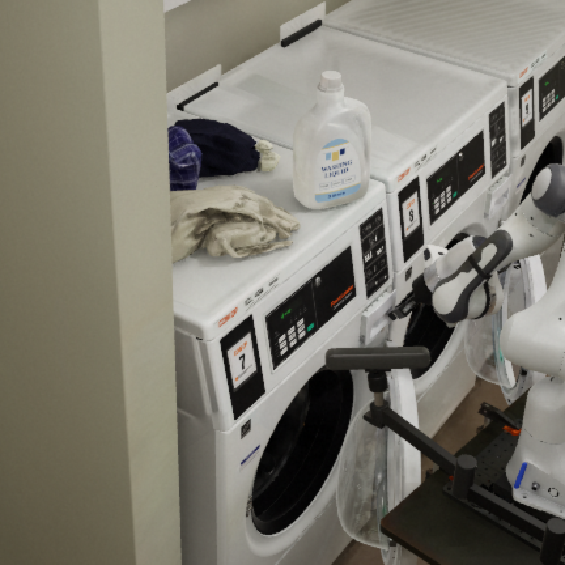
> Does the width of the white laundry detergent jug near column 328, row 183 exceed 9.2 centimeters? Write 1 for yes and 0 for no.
1
